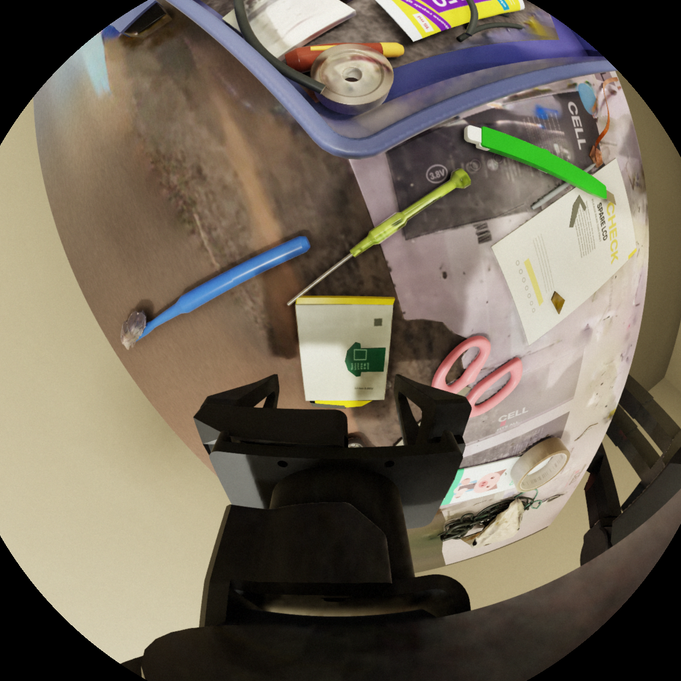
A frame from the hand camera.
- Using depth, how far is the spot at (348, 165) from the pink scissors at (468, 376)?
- 193mm.
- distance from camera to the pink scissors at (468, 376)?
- 217mm.
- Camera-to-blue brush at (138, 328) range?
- 185mm.
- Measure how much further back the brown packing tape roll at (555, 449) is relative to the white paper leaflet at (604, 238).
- 98mm.
